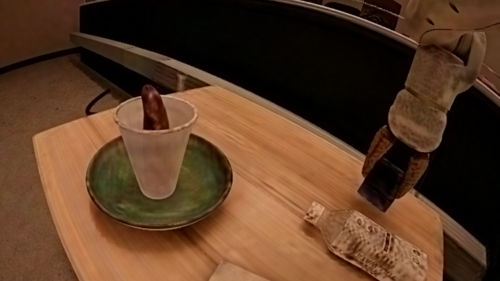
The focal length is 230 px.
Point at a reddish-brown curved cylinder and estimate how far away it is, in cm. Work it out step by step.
Position in the image: (156, 114)
Edge pixels: (142, 108), (165, 106)
Span in the image = √((165 - 142)² + (108 - 106)²) = 23 px
Actual span ≈ 2.9 cm
Depth = focal length · actual span / span in the image = 230 · 2.9 / 23 = 29.0 cm
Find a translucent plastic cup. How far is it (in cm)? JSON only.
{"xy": [152, 159], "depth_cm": 24.4}
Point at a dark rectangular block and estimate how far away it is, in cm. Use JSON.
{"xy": [375, 181], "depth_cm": 30.0}
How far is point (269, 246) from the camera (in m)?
0.283
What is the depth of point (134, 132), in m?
0.210
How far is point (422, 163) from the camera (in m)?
0.250
